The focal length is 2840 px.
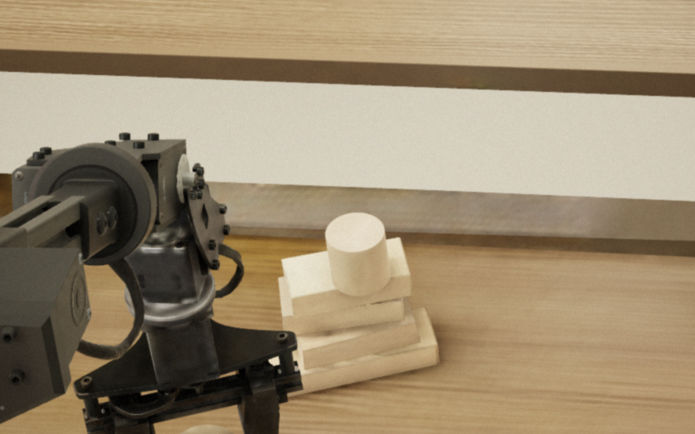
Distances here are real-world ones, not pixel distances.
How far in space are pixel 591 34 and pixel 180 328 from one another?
0.939 feet

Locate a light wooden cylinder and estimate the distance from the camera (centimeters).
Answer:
(362, 276), 138.7 centimeters

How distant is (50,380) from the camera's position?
0.940 meters

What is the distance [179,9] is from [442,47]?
14.4 cm

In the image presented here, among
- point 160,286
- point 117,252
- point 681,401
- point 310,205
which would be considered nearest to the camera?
point 117,252

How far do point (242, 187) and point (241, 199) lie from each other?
0.40 inches

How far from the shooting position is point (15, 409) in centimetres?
94.8

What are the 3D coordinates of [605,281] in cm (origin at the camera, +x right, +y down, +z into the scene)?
(13.4, 3.4, 147.1)

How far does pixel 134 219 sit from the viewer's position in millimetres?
1136

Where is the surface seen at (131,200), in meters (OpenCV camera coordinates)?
(-0.086, -0.007, 1.135)

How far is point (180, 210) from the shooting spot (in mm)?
1214

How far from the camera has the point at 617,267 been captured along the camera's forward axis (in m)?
1.478

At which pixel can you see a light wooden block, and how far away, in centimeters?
(391, 334), 142.2 centimeters

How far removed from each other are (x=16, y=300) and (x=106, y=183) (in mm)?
196

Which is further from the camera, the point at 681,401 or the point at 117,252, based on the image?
the point at 681,401

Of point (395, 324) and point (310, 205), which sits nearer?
point (395, 324)

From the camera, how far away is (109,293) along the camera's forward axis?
4.935 feet

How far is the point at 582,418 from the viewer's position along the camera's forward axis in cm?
139.7

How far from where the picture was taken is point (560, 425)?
1395mm
